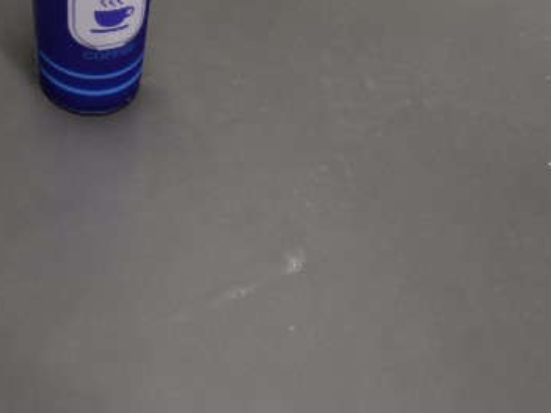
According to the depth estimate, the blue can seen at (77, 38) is 28 centimeters from the camera.
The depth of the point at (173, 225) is 31 centimeters.
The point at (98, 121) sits 33 centimeters from the camera.
